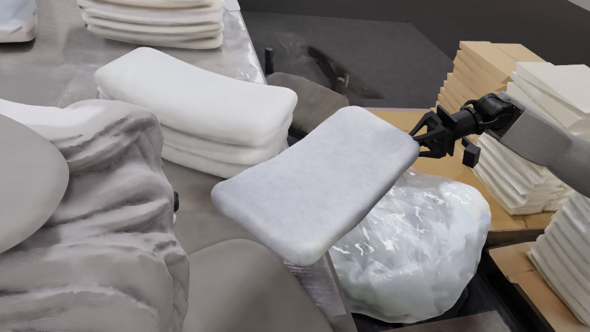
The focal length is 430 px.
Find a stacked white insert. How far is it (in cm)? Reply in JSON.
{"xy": [210, 93], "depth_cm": 104.3}
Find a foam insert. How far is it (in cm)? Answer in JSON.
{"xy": [330, 167], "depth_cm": 80.8}
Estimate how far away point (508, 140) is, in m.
0.942
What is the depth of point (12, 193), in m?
0.437
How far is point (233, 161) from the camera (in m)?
0.984
